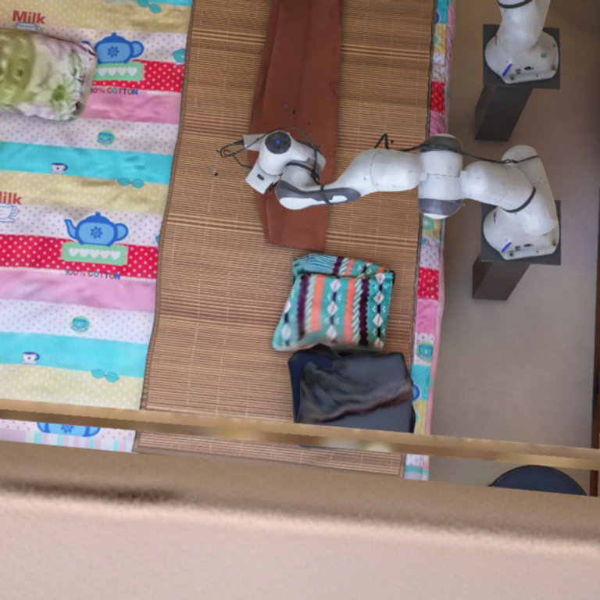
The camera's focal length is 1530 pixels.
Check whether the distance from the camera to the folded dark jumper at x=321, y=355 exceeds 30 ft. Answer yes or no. No.
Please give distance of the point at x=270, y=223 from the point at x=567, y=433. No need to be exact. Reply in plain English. I get 4 ft.
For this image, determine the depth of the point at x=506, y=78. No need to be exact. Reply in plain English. Roughly 15 ft.
